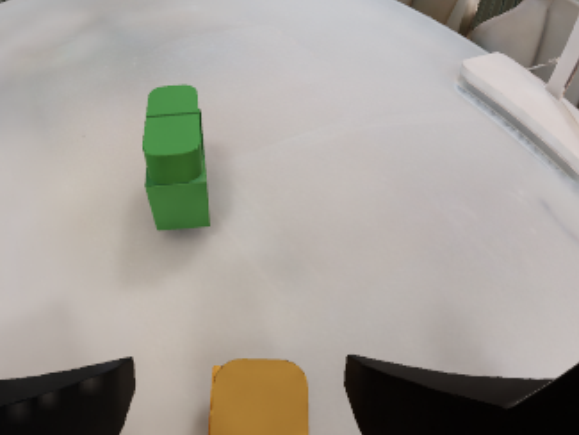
Q: Could you work out the distance between the green block located at column 180, row 209 and the white desk lamp located at column 524, row 86 in cm? Leave out the unit.
A: 43.7
Q: How much is the distance from the surface at column 483, row 25 to the surface at column 182, row 104 in cm? Leave out the unit.
A: 58.5
Q: Which is farther out, the green block located at column 180, row 209 or the white desk lamp located at column 524, row 86?
A: white desk lamp
Q: Based on this photo, what's the distance between the surface at column 366, row 426 and the surface at column 113, row 414 in cm? Leave out the unit.
A: 5.9
Q: Who is nearer to the camera, the surface at column 366, row 426 or the surface at column 182, row 104?
A: surface at column 366, row 426
Q: Please give distance of the surface at column 198, row 218 from the surface at column 355, row 362. I need it in cm. Leave out the unit.
A: 12.5
